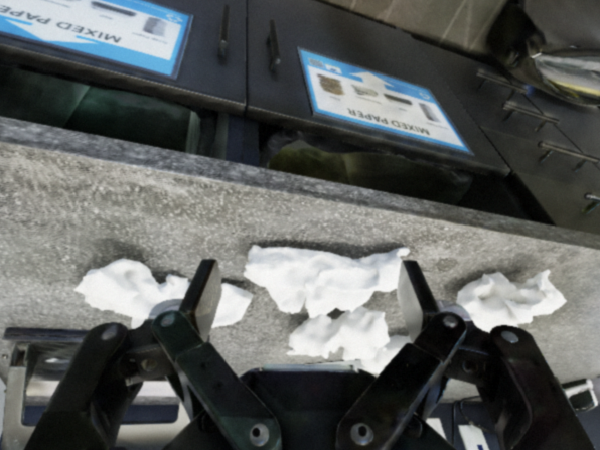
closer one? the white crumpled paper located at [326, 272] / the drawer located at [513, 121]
the white crumpled paper
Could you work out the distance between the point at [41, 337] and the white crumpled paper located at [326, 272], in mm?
about 405mm
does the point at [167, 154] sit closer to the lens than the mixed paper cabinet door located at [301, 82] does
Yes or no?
yes
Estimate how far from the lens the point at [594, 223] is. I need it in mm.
about 582mm
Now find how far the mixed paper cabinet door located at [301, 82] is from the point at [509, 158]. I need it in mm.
about 397mm
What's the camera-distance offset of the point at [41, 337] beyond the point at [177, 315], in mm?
about 366mm
